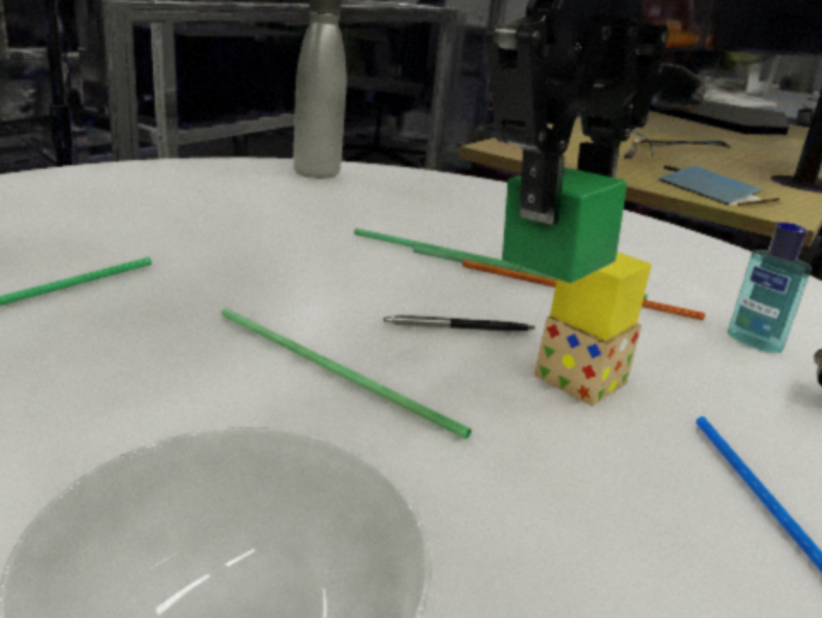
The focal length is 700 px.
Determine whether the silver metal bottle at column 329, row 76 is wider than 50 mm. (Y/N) Y
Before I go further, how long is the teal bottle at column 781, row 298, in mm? approx. 85 mm
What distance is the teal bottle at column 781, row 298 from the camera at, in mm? approx. 616 mm
